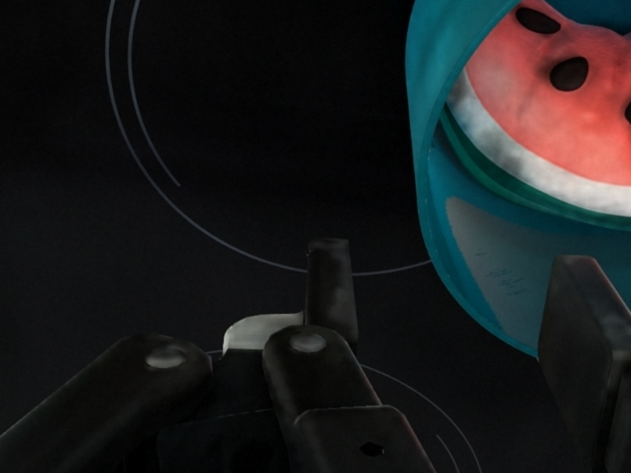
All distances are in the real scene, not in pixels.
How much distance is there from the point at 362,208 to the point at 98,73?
0.091 meters

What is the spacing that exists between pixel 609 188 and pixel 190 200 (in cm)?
13.0

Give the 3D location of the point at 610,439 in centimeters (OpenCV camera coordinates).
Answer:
(4.3, 3.0, 13.7)

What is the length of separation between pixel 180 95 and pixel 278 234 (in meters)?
0.057

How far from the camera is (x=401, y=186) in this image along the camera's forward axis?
29.3 centimetres

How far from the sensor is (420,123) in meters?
0.201

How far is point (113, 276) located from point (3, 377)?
0.066 meters

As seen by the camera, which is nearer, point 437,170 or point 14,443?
point 14,443

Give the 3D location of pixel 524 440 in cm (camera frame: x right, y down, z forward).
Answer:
(8.0, 7.8, 35.7)

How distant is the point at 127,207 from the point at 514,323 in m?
0.132

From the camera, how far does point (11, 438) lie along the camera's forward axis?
0.326ft

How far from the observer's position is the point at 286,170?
290mm

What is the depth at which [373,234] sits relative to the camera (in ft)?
0.996

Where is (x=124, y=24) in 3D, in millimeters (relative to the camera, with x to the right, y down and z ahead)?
(-54, -60, 264)

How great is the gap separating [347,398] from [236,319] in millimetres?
216

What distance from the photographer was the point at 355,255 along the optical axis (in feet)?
1.012

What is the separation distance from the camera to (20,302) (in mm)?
321

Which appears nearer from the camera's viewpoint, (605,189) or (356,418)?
(356,418)

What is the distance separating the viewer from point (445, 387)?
34.1cm

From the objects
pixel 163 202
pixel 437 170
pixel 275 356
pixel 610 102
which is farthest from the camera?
pixel 163 202

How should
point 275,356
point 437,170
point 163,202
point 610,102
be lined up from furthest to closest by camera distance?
1. point 163,202
2. point 437,170
3. point 610,102
4. point 275,356

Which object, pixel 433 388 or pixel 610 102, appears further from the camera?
pixel 433 388

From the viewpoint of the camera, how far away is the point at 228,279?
0.314 m
